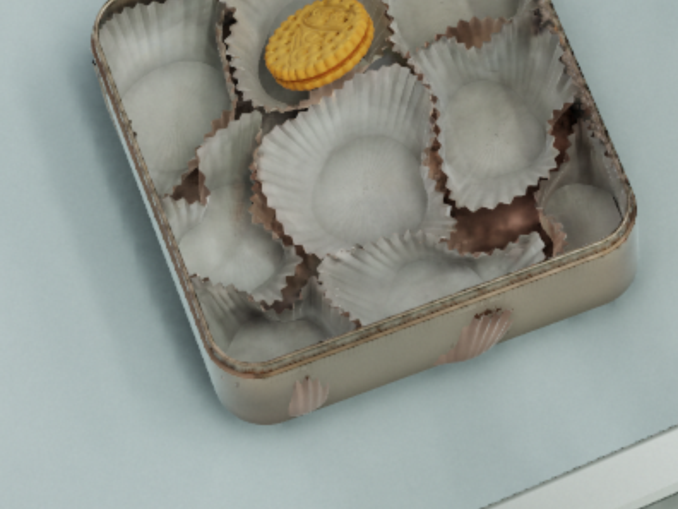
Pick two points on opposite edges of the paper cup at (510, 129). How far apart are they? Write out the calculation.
Physical size ~ 6.3 cm
Opposite edges: (483, 41), (527, 184)
Size in pixels = sqrt((527 - 483)**2 + (184 - 41)**2) = 150 px
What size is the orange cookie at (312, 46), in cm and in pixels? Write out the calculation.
Physical size ~ 4.7 cm
Opposite edges: (271, 73), (367, 13)
Size in pixels = sqrt((367 - 271)**2 + (73 - 13)**2) = 113 px
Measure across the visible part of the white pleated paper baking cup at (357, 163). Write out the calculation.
Physical size ~ 7.4 cm
Opposite edges: (260, 181), (429, 150)
Size in pixels = sqrt((429 - 260)**2 + (181 - 150)**2) = 172 px
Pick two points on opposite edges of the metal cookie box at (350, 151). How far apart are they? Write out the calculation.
Physical size ~ 20.0 cm
Opposite edges: (152, 224), (580, 68)
Size in pixels = sqrt((580 - 152)**2 + (224 - 68)**2) = 456 px
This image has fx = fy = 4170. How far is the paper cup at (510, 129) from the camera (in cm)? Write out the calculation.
Distance = focal length * physical size / size in pixels = 4170 * 6.3 / 150 = 175.1 cm
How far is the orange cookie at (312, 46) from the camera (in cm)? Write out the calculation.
Distance = focal length * physical size / size in pixels = 4170 * 4.7 / 113 = 173.4 cm
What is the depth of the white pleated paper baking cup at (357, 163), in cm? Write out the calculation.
Distance = focal length * physical size / size in pixels = 4170 * 7.4 / 172 = 179.4 cm
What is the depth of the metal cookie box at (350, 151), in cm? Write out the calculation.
Distance = focal length * physical size / size in pixels = 4170 * 20.0 / 456 = 182.9 cm
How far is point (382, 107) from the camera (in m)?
1.763
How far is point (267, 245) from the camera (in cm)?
175.1
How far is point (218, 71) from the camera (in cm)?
178.5
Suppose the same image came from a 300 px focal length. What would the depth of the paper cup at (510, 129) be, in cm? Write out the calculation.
Distance = focal length * physical size / size in pixels = 300 * 6.3 / 150 = 12.6 cm
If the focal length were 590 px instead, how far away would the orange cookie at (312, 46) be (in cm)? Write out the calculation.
Distance = focal length * physical size / size in pixels = 590 * 4.7 / 113 = 24.5 cm
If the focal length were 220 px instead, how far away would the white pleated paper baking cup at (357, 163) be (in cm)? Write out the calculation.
Distance = focal length * physical size / size in pixels = 220 * 7.4 / 172 = 9.5 cm
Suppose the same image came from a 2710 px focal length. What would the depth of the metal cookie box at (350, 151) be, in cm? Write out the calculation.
Distance = focal length * physical size / size in pixels = 2710 * 20.0 / 456 = 118.9 cm
